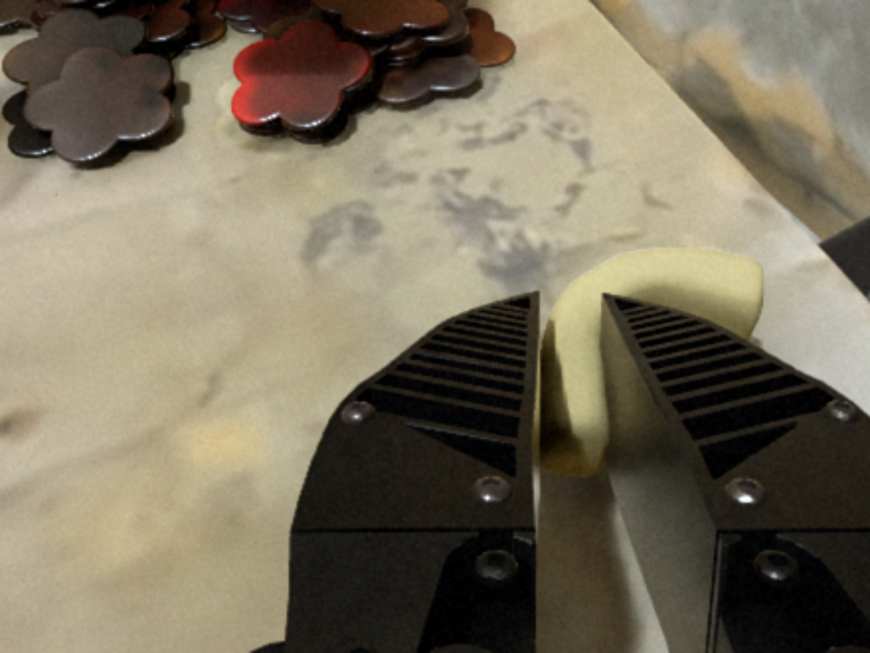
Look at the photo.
Q1. Is the flower-shaped disc at column 439, row 66 left or right of the gripper, and by how much, in centimeters?
A1. Left: 3.0 cm.

Q2. Give me the range from the camera to the flower-shaped disc at column 439, row 66. (in centimeters)
A2. 23.1 cm.

